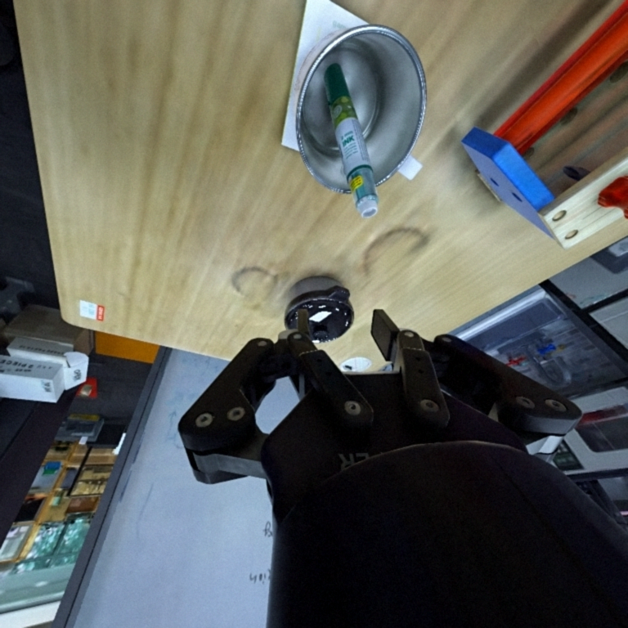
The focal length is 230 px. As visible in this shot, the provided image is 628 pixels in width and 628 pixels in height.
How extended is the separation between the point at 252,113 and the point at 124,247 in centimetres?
25.9

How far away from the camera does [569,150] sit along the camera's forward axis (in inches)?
10.30

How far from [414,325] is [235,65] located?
0.519 metres

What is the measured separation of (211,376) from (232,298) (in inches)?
30.62

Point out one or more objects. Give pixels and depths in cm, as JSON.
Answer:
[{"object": "green marker", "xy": [350, 150], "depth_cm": 17.5}, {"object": "grey pot", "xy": [311, 284], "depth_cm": 38.2}]

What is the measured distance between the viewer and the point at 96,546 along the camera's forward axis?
614 millimetres

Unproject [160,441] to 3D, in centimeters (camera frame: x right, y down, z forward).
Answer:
(-56.6, 46.9, 83.8)

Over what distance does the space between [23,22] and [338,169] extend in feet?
0.888

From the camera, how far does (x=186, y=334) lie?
50.0 cm

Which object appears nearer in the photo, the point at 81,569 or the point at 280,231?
the point at 280,231

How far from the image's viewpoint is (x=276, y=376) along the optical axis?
4.78 inches

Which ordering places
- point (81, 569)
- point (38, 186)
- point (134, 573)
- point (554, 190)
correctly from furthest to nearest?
point (38, 186), point (134, 573), point (81, 569), point (554, 190)

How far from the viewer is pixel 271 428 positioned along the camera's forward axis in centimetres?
103.7

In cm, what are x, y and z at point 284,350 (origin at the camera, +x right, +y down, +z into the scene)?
(-1.5, 1.9, 12.0)

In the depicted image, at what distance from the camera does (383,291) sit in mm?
444

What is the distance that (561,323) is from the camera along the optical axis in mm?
701

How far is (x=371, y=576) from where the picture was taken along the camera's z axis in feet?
0.099

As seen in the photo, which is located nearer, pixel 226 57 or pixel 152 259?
pixel 226 57
